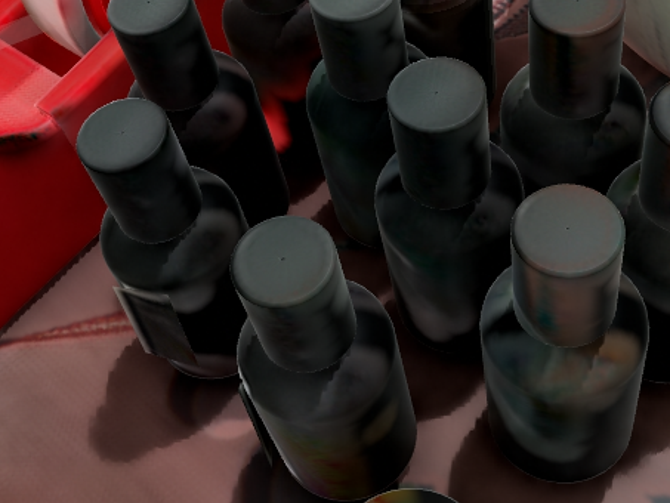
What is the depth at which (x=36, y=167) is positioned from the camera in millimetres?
279

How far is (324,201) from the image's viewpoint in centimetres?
30.9

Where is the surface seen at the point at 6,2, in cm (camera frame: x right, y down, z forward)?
(-9.8, -7.4, 30.1)

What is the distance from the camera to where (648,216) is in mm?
219

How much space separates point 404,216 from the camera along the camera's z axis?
0.233 m

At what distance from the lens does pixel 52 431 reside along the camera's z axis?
282 millimetres

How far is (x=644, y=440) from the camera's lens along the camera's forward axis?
0.254 m

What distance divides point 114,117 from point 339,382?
0.247 feet

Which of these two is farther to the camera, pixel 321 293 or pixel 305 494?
pixel 305 494

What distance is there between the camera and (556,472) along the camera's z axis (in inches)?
9.60

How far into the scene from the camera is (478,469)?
25.7cm

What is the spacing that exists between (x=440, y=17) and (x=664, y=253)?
95mm

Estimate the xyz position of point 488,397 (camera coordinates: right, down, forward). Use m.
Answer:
(0.036, 0.034, 0.240)

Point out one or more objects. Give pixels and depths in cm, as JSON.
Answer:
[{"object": "dark bottle", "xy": [580, 361], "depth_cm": 20.6}]

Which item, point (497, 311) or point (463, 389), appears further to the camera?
point (463, 389)

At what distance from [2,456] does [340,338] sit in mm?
123

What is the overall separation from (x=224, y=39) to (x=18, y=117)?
69 mm
